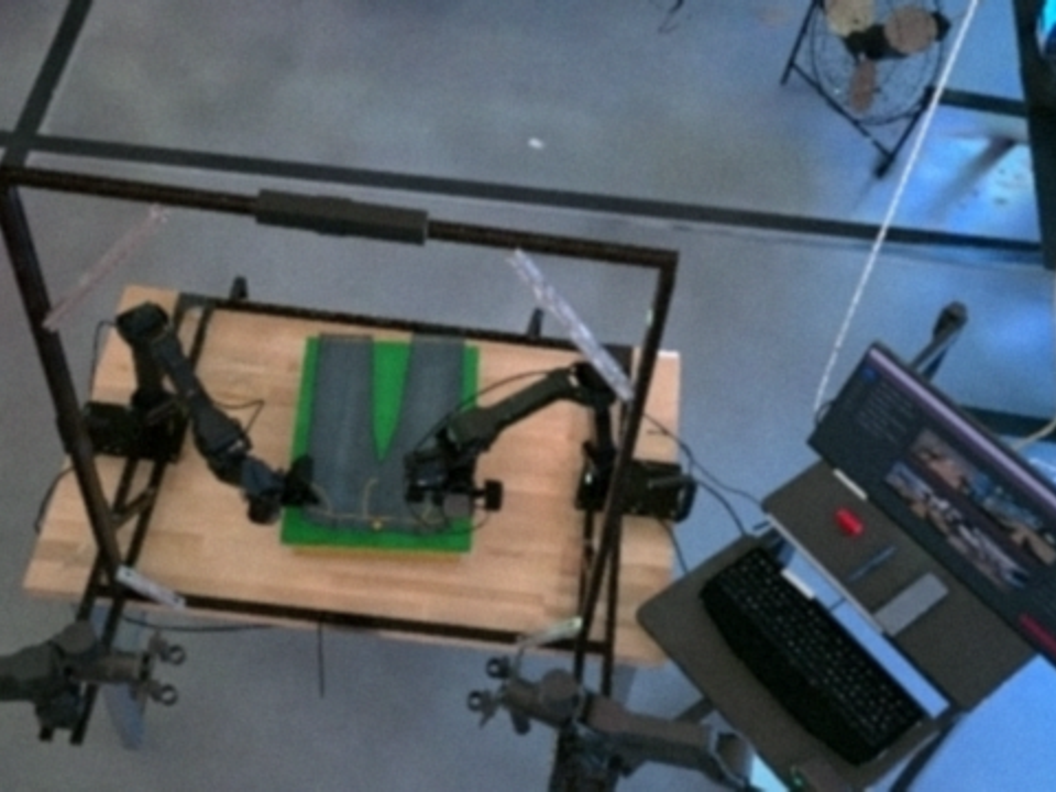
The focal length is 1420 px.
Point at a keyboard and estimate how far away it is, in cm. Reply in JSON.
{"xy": [872, 705], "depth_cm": 259.6}
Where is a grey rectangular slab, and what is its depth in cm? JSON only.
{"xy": [887, 617], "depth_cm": 260.8}
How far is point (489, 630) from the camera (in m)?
2.67
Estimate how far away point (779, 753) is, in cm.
253.7
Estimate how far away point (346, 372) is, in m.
2.90
